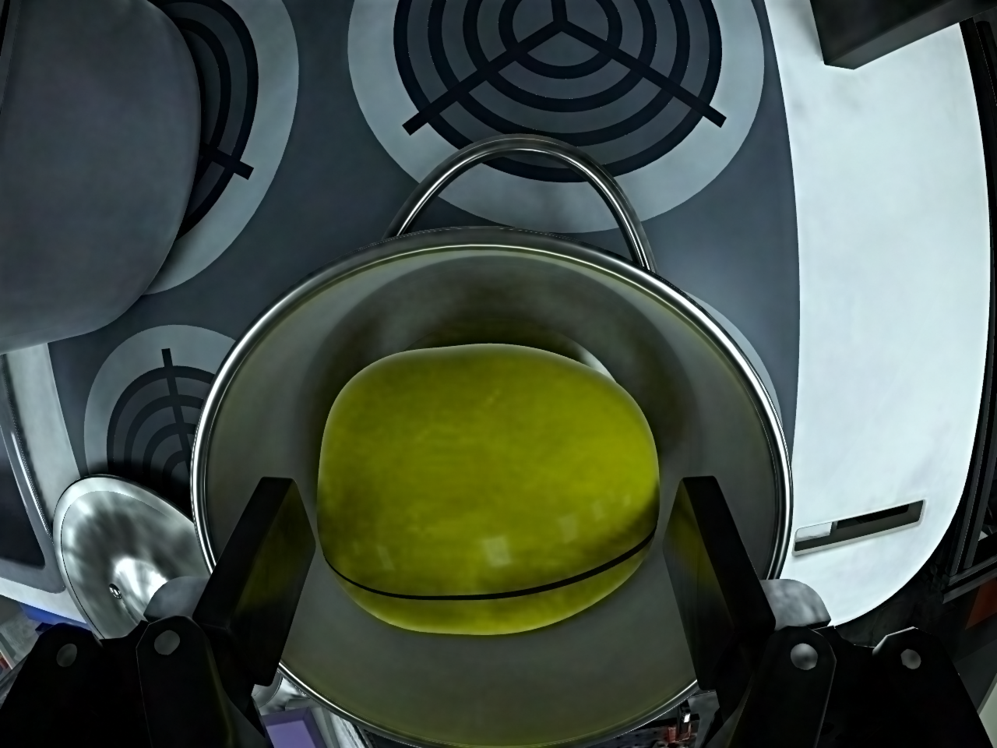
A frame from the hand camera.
Distance from the claw tips to pixel (804, 192) is estimated at 12 centimetres.
The separation between the fingertips and pixel (440, 209) measures 7 centimetres.
Horizontally, pixel (965, 586) is offset from the gripper to the right.
To aim directly at pixel (965, 586), the end effector must shift, in its own camera frame, down.
The remaining forward travel before the fingers are even with pixel (965, 586) is 3 centimetres.
